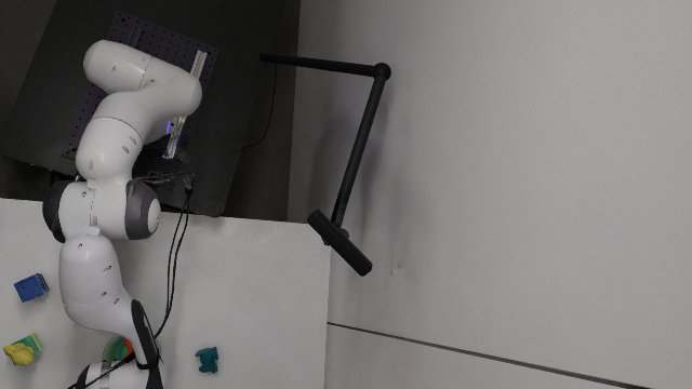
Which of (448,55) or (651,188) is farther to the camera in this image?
(448,55)

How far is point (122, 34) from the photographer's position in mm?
1632

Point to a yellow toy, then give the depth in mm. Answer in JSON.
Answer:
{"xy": [17, 353], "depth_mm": 1375}

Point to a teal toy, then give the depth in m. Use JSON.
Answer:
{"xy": [212, 367], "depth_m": 1.662}

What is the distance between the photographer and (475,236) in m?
1.077

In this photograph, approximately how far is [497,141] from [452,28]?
1.109 feet

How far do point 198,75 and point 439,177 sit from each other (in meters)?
0.828

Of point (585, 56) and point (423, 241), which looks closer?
point (585, 56)

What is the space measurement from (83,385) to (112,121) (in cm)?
54.8

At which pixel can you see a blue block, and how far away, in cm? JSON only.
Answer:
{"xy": [31, 287], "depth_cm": 147.1}

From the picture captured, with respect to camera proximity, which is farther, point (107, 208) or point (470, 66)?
point (470, 66)

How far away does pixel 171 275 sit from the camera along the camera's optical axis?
1693 mm

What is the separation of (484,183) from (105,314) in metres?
0.763

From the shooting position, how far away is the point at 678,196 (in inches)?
26.59

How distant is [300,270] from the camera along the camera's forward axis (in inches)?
72.03

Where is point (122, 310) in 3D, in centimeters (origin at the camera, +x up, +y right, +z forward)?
(-22.7, -43.7, 111.2)

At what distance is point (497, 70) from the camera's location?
1060mm

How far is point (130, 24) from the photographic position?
64.70 inches

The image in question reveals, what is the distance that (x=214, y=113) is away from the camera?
5.585ft

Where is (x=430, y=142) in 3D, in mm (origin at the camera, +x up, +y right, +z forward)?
(119, 192, 1285)
